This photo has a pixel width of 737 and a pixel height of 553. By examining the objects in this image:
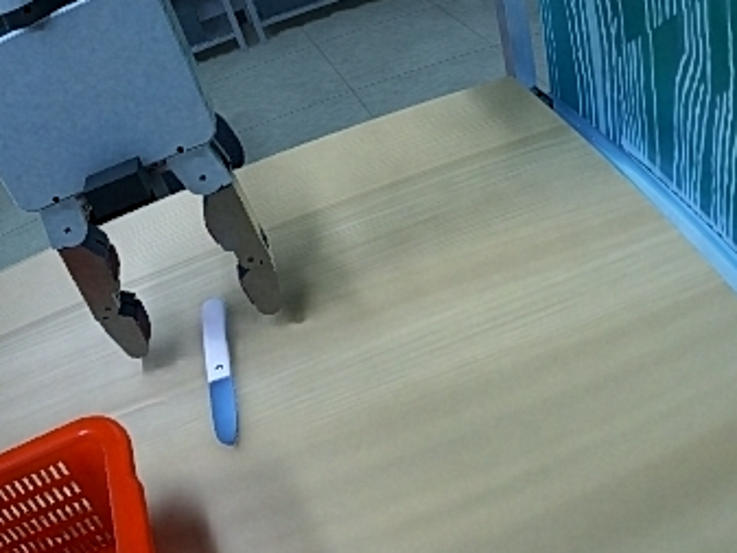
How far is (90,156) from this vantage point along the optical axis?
439 mm

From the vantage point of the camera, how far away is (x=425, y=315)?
55.6 centimetres

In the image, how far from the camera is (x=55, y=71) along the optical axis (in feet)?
1.302

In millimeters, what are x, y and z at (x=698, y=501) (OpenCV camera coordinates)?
(211, 132, 385)

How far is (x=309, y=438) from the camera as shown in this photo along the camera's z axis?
0.489m

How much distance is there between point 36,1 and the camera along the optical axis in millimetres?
364

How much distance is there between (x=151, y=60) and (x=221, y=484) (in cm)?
29.7

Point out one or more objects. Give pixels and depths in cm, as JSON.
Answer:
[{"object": "pale handled knife", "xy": [221, 405], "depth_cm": 52.4}]

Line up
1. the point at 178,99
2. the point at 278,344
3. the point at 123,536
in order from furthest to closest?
the point at 278,344 → the point at 178,99 → the point at 123,536

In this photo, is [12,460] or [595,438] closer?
[12,460]

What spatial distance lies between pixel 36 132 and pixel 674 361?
469 mm

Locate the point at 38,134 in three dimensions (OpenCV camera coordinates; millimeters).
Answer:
(-215, -100, 419)

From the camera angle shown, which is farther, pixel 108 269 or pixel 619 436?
pixel 108 269

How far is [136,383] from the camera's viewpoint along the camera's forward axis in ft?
1.874

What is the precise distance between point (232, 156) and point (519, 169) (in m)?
0.859

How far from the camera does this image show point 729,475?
1.288ft

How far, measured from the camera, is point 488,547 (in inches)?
15.61

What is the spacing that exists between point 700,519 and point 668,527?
23 millimetres
